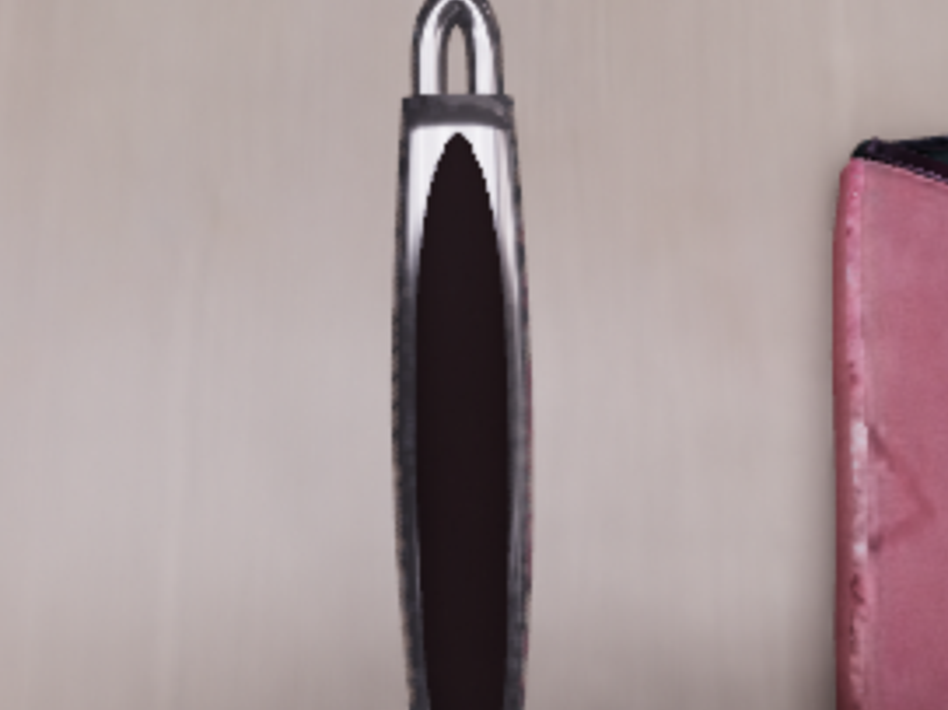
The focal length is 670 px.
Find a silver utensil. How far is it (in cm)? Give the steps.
Position in the image: (439, 368)
Endpoints: (395, 542), (531, 542)
Size in pixels = 531 - 395 = 136 px
Physical size ~ 1.8 cm
Depth = focal length * physical size / size in pixels = 670 * 1.8 / 136 = 8.9 cm
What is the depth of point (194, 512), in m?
0.27
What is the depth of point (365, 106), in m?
0.29
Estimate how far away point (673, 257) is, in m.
0.28
